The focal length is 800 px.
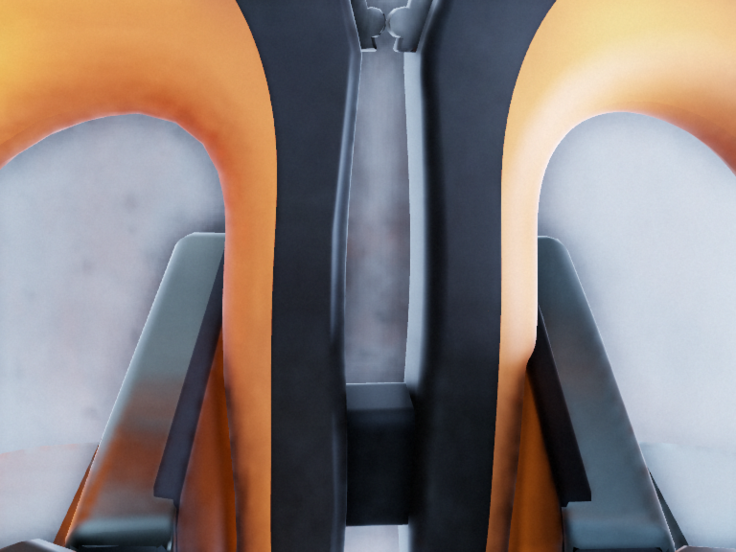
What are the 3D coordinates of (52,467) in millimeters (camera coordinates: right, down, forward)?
(-22, 14, 57)

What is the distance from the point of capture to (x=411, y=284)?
0.067 meters

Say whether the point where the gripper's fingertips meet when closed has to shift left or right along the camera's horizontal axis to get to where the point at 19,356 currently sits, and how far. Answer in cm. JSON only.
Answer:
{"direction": "left", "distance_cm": 4.0}

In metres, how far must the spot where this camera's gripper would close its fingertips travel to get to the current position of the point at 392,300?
0.004

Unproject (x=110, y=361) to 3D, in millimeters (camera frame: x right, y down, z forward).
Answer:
(-29, 10, 91)

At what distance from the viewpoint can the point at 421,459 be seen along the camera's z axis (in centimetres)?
6.3

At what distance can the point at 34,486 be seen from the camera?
2.18 inches

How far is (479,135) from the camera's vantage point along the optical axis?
0.055 m

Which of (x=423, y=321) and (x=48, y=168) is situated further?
(x=48, y=168)

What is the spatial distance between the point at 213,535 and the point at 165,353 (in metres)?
0.014

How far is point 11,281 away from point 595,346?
2.49 inches

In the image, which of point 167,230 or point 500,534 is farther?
point 167,230

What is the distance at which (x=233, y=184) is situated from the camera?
0.185 feet

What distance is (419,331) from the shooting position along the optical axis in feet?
0.205

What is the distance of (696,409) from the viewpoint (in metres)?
0.091

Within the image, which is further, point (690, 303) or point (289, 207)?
point (690, 303)

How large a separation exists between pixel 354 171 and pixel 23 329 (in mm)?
41

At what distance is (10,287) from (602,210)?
0.215 ft

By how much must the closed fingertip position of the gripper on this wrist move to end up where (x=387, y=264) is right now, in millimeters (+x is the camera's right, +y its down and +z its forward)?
(2, -5, 2)

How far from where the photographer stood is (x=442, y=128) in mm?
54

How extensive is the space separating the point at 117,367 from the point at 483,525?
0.048 meters

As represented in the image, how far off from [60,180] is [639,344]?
66 millimetres

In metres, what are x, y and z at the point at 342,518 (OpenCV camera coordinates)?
(-0.002, 0.019, 0.064)

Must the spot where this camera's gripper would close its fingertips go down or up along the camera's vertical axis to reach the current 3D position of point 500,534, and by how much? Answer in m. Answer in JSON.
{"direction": "down", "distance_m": 0.017}

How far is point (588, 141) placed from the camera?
8.3cm
